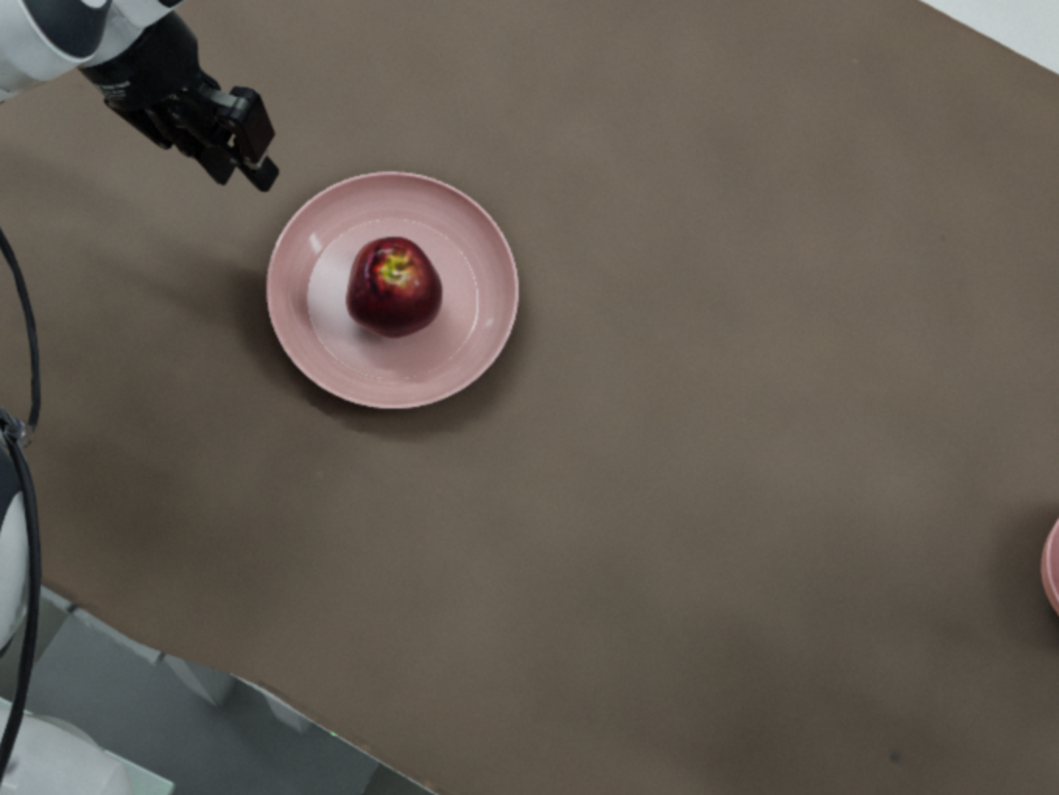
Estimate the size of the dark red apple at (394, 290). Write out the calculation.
True size ≈ 8.0 cm
Opposite edges: (394, 237), (394, 337)
Apparent size = 337 − 237 = 100 px
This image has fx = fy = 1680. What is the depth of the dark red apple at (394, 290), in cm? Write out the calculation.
Depth = focal length × true size / apparent size = 1680 × 8.0 / 100 = 134.4 cm
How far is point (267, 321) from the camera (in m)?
1.334
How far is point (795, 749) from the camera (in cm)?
126.2
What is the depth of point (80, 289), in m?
1.332
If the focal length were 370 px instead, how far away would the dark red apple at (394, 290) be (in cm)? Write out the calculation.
Depth = focal length × true size / apparent size = 370 × 8.0 / 100 = 29.6 cm
